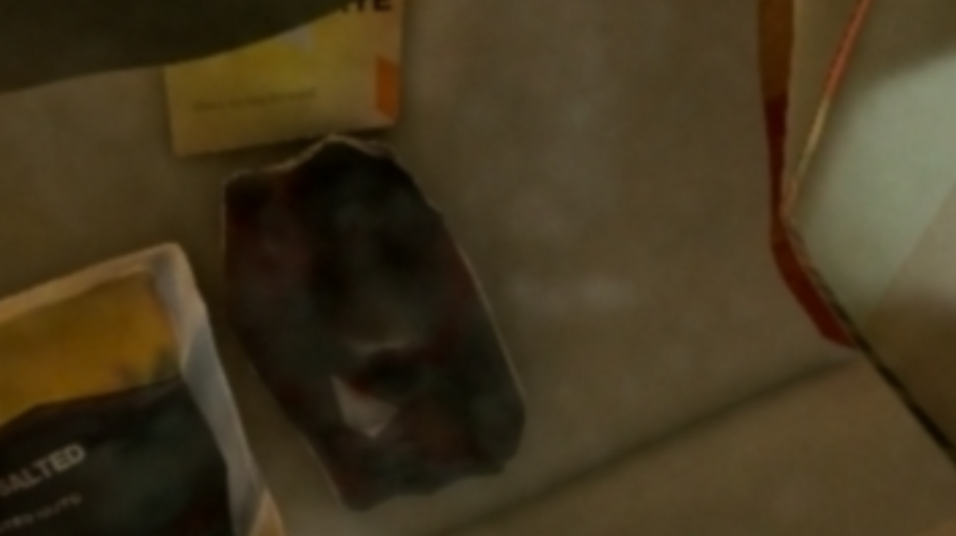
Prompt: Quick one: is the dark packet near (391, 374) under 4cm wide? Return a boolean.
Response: False

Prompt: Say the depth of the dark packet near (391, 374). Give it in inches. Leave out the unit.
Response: 14.5

